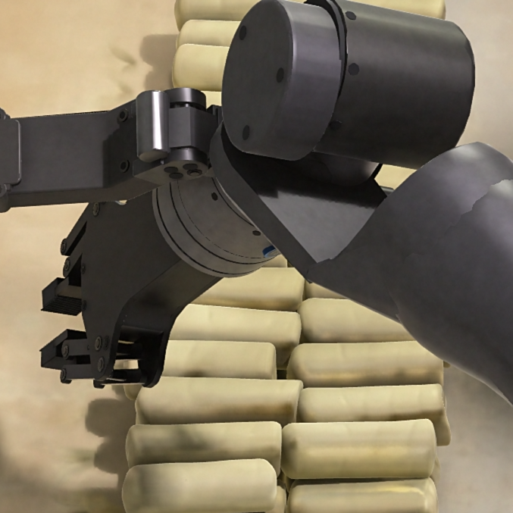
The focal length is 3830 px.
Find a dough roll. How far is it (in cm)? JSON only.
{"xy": [387, 452], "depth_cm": 163.5}
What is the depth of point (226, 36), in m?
1.87
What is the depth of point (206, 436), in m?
1.64
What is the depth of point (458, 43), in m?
1.40
